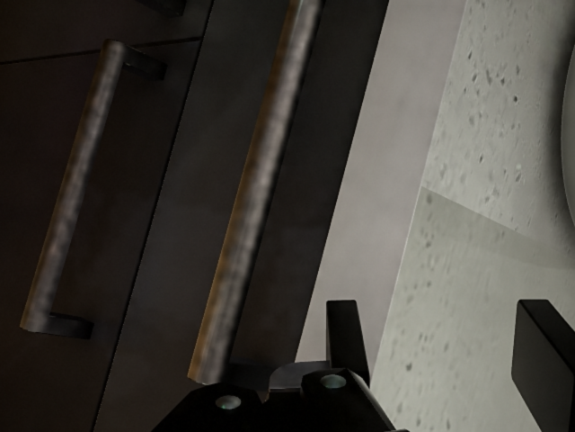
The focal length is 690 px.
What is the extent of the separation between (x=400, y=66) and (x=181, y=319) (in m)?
0.172

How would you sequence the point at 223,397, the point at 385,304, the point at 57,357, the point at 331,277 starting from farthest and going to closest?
the point at 57,357, the point at 331,277, the point at 385,304, the point at 223,397

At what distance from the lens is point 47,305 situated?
1.276 feet

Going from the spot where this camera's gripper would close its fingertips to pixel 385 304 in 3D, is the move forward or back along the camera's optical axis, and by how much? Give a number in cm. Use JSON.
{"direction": "forward", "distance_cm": 6.6}

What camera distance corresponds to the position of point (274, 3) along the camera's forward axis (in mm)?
361

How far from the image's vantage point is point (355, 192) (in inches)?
10.13

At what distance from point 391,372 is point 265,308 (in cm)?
8.6

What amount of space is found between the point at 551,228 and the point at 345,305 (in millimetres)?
175

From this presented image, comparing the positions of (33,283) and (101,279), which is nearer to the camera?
(33,283)

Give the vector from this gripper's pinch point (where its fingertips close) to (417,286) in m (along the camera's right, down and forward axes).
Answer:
(0.010, -0.004, 0.074)

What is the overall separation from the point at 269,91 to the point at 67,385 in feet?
0.766

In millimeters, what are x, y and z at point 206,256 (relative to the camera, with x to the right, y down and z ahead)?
(-41, 21, 350)

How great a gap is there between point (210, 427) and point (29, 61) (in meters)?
0.546

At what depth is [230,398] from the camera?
0.116 m

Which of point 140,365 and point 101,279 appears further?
point 101,279

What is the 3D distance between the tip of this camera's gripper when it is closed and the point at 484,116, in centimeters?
11.7

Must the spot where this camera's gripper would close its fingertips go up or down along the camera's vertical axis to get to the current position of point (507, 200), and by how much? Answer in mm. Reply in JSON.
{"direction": "up", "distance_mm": 35}

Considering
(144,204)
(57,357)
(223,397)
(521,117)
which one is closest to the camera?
(223,397)

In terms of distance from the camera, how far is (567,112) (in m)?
0.284

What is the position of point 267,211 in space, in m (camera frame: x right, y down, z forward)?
(-0.008, -0.002, 0.285)

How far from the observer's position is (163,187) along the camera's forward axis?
39.3 centimetres

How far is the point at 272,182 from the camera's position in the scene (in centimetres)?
28.5

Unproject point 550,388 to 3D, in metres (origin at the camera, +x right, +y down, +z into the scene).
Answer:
(0.054, 0.035, 0.142)

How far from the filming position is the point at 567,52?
29.4 cm

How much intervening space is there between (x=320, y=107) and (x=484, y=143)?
0.278ft

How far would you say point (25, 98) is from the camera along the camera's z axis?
0.572 m

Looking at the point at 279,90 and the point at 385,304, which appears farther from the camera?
the point at 279,90
